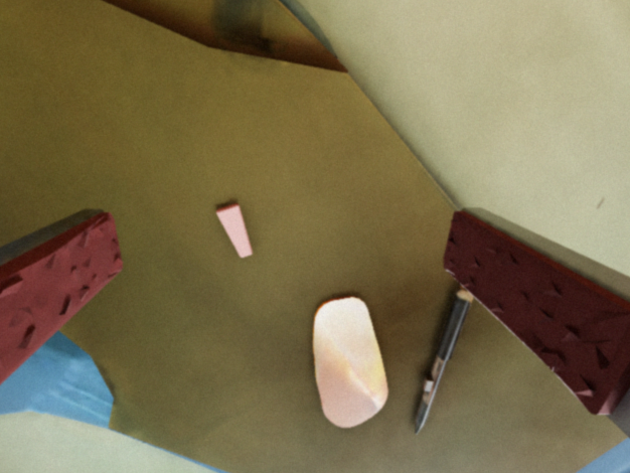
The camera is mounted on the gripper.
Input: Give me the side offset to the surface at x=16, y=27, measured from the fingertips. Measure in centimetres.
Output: 12.9 centimetres to the left
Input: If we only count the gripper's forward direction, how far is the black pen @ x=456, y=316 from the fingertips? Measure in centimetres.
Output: approximately 10.2 centimetres
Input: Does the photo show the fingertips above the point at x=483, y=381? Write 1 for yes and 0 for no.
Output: 1
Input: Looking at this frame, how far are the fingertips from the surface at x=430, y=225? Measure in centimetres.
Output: approximately 15.3 centimetres
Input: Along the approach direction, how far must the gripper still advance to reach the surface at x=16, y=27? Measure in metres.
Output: approximately 0.086 metres
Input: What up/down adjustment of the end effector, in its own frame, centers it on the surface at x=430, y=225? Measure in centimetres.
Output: 4.1 centimetres down
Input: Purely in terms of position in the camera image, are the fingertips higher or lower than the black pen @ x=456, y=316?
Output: higher
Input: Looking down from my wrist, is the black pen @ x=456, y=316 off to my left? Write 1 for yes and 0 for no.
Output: 0
